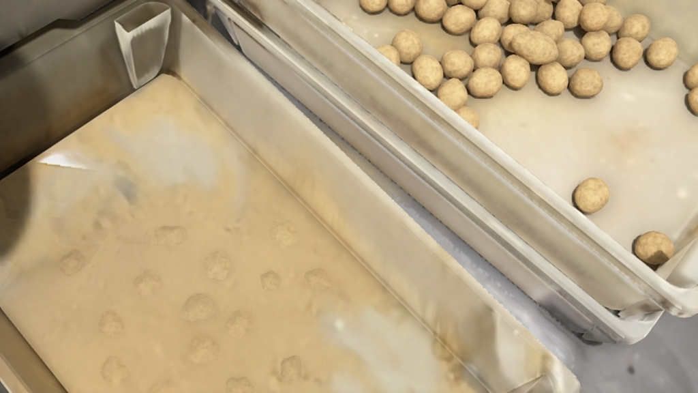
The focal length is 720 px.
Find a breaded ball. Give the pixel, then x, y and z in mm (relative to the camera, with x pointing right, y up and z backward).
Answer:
(547, 48), at (177, 132, -639)

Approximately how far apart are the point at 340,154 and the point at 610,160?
0.25m

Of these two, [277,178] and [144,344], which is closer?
[144,344]

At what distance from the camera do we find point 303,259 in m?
0.64

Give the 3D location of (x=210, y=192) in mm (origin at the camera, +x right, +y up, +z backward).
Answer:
(-128, 4, -661)

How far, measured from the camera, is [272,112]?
619mm

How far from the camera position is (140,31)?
2.106 ft

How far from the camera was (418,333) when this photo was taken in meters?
0.62

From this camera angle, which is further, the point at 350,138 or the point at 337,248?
the point at 350,138

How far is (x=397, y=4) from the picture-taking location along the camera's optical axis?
26.32 inches

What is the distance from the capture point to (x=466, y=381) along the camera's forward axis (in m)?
0.61

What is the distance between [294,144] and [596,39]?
11.74 inches

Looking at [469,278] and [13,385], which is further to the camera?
[469,278]

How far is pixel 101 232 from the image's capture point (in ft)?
2.07

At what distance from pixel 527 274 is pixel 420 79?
0.20 metres

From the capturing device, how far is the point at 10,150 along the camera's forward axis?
642 millimetres

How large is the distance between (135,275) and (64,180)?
4.60 inches

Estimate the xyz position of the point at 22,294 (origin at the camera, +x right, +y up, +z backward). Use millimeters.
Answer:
(-273, -82, -598)
